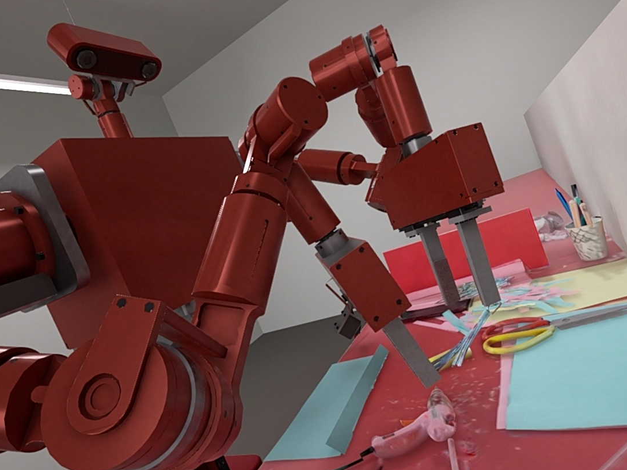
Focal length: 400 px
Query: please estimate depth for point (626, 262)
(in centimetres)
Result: about 79 centimeters
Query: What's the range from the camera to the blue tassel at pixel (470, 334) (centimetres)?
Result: about 44 centimeters
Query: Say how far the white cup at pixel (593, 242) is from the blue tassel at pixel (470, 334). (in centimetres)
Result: about 59 centimeters
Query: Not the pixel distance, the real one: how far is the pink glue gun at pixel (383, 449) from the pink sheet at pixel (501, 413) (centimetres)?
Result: about 16 centimeters
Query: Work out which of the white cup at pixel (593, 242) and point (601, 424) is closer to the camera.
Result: point (601, 424)
